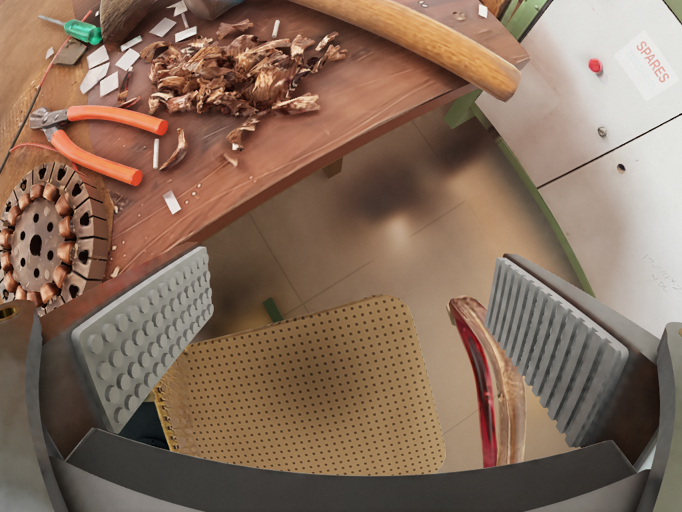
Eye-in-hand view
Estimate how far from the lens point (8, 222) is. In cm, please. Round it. 17 centimeters
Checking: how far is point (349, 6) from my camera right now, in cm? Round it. 19 centimeters
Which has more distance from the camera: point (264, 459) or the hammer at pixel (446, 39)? point (264, 459)
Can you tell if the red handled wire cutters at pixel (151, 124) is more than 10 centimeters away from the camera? yes
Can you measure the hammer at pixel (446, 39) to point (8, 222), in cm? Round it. 37 centimeters
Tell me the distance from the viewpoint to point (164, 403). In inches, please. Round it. 18 inches
